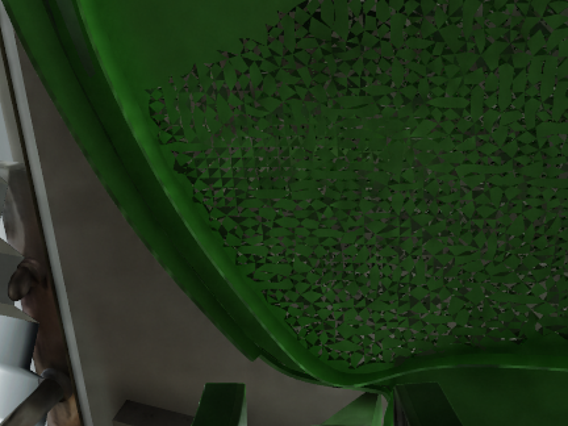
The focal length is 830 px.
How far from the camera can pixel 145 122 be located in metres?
0.22

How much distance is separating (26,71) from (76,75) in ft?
0.61

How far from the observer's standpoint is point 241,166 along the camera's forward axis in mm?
226

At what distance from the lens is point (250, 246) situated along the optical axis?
242mm

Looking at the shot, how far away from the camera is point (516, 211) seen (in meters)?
0.22

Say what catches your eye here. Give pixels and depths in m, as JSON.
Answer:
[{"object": "bin", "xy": [525, 391], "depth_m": 0.239}]

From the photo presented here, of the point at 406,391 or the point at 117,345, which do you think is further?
the point at 117,345

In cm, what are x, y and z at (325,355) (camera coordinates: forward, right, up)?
(26.0, 1.3, -4.5)

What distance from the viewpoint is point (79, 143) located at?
21.2 cm

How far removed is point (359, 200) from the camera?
22.9 centimetres

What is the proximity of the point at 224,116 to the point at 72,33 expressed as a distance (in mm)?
43

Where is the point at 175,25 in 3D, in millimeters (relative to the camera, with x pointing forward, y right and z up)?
(201, -26, 45)

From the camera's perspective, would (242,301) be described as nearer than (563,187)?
No

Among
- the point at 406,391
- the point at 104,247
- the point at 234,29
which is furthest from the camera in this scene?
the point at 104,247

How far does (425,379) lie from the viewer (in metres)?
0.25

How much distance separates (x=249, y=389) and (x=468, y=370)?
0.639ft

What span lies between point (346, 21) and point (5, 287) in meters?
0.41

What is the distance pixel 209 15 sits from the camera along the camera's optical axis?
0.653 feet
